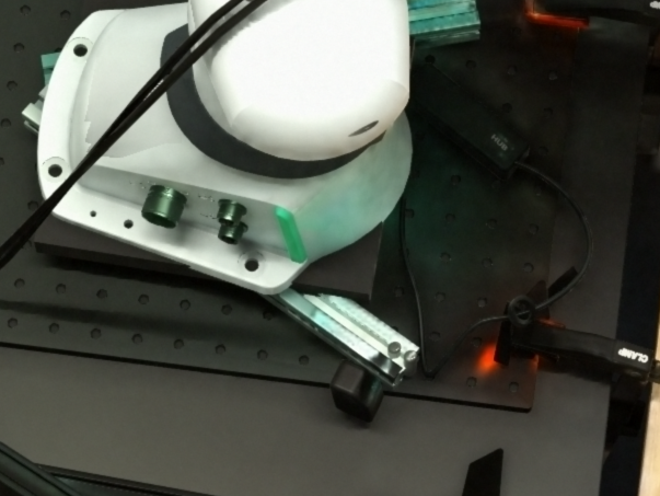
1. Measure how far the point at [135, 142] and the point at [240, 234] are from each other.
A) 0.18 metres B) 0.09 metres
B) 0.09 metres
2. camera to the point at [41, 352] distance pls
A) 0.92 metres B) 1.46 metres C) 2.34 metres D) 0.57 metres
C) 2.34 metres
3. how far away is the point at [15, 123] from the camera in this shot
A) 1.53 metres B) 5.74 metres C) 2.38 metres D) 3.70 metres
C) 2.38 metres
